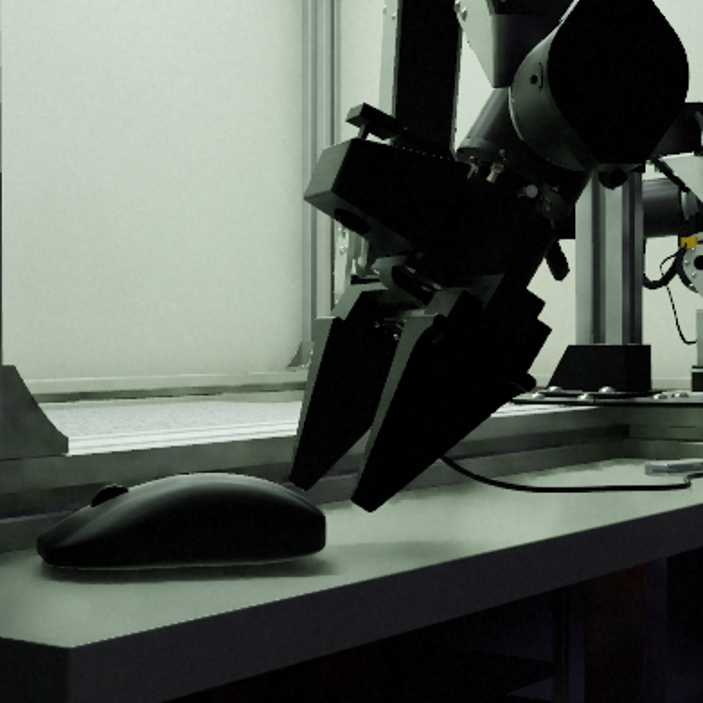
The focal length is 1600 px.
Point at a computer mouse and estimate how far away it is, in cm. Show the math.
Pixel: (256, 536)
Edges: (54, 526), (323, 514)
Size in the image = √((323 − 54)² + (526 − 514)²) = 269 px
Real size ≈ 10.8 cm
Distance = focal length × real size / size in the image = 1600 × 10.8 / 269 = 64.2 cm
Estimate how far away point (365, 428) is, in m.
0.732
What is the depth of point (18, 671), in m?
0.493
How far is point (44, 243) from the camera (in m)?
1.822
